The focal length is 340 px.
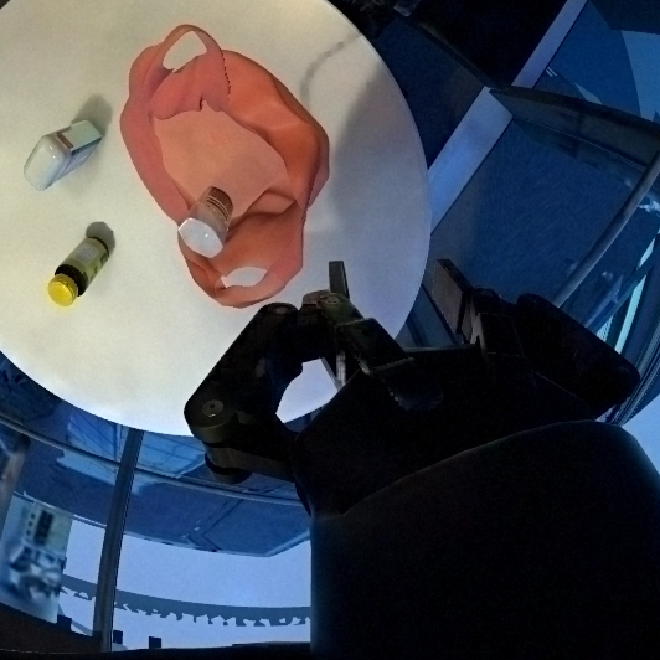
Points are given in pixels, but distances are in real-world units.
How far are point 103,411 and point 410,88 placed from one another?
61.55 inches

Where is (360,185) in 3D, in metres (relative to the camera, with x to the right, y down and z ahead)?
(0.038, -0.175, 0.385)

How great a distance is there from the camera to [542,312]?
0.110 meters

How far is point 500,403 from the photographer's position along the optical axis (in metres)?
0.072

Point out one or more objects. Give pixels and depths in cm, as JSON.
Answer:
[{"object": "salmon-pink bag", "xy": [163, 122], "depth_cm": 30.0}, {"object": "dark bottle", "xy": [82, 272], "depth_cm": 33.5}]

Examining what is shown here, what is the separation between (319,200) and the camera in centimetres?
39.3

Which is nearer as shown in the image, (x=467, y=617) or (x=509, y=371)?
(x=467, y=617)

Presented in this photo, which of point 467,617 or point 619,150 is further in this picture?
point 619,150

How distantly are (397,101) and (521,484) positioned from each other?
1.302 feet

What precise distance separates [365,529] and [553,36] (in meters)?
1.983

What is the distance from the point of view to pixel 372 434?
7.4cm

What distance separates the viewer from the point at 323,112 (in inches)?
12.60

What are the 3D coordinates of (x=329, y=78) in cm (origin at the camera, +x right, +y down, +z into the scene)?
(0.2, -26.8, 29.4)

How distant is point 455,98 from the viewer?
117.7 centimetres

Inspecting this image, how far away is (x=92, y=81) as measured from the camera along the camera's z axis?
0.245m

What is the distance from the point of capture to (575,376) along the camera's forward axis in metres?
0.093

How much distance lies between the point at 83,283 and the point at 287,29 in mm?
377

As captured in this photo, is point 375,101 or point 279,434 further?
point 375,101
